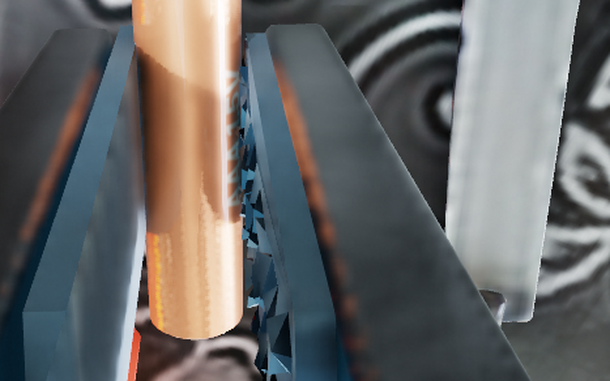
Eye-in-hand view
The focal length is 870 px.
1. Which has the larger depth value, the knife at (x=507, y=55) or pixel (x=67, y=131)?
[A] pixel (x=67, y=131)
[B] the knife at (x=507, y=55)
[B]
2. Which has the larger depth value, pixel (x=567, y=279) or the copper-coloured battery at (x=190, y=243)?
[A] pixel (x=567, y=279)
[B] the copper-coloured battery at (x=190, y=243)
[A]
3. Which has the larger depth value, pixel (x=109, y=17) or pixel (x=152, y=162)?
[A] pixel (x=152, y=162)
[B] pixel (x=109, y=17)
[B]
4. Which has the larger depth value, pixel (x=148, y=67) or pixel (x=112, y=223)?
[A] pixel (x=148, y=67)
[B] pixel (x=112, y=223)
[A]
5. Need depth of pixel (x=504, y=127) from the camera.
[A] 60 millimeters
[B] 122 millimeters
[B]
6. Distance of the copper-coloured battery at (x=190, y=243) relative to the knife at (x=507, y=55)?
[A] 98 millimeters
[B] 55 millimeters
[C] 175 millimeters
[B]
